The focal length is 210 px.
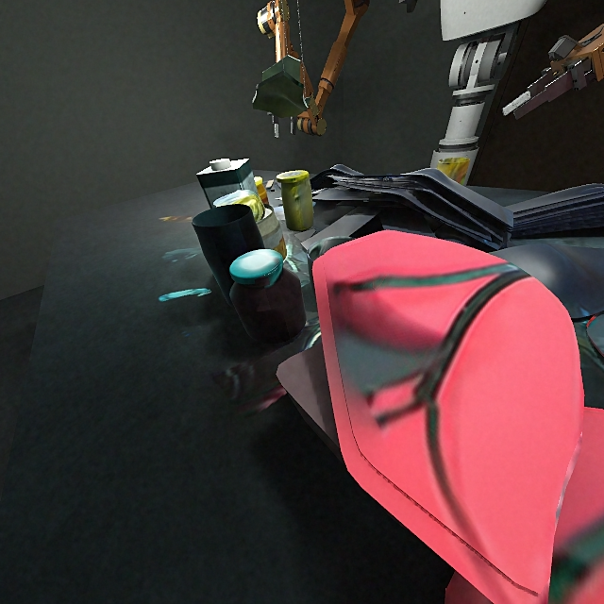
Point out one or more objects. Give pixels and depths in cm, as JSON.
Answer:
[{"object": "dark jar", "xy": [265, 307], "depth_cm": 22.2}]

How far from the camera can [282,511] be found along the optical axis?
0.494 feet

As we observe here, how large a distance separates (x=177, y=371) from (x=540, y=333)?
0.332 metres

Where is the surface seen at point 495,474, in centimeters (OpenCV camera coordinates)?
(9.1, 8.1, 9.9)

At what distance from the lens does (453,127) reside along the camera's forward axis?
829 millimetres

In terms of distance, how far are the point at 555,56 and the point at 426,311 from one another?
57.0cm

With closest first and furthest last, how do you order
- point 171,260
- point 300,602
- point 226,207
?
point 300,602 → point 226,207 → point 171,260

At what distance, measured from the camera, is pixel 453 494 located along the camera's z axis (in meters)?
0.096

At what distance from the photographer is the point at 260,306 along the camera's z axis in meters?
0.222

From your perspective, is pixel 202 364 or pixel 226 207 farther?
pixel 226 207

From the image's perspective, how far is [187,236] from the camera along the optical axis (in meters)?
0.590

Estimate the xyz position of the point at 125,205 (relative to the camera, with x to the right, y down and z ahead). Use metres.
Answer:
(-0.842, -0.463, 1.007)

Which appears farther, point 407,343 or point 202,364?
point 202,364

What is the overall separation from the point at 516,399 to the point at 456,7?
1.124 metres

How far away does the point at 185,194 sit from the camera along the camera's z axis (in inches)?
39.90

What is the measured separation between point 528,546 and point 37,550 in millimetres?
301

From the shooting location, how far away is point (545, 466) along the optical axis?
9.9 cm

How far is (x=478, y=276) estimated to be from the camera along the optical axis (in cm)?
17.5
